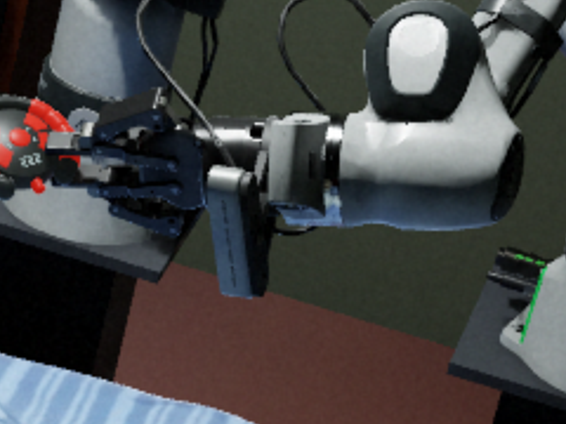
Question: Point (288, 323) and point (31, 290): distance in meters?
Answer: Roughly 0.90 m.

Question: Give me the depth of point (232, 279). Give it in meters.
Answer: Approximately 3.30 m.

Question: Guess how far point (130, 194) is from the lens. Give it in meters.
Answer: 3.36 m from the camera.

